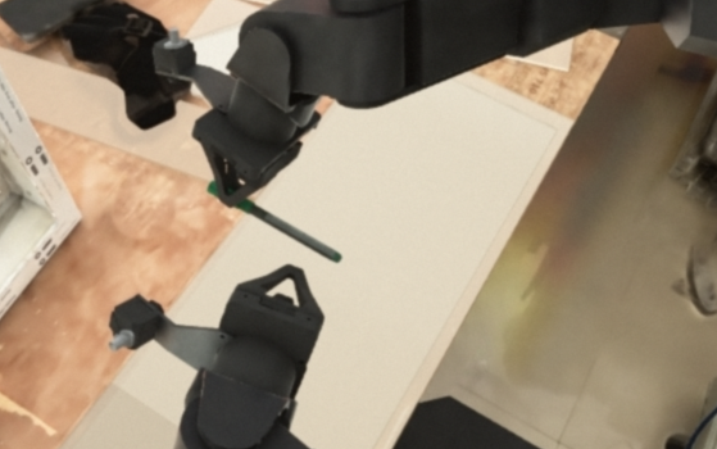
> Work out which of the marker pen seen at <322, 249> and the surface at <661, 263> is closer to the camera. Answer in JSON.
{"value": "marker pen seen at <322, 249>"}
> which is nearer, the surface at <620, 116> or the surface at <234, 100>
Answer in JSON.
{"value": "surface at <234, 100>"}
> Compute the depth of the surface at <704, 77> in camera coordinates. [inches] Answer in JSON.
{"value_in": 82.9}
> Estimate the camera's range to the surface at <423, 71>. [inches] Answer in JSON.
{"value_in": 19.5}
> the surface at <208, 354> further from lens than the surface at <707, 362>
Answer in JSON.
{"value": false}
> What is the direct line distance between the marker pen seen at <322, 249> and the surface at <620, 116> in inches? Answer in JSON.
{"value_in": 64.2}
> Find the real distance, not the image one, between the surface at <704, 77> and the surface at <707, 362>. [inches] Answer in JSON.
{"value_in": 35.3}
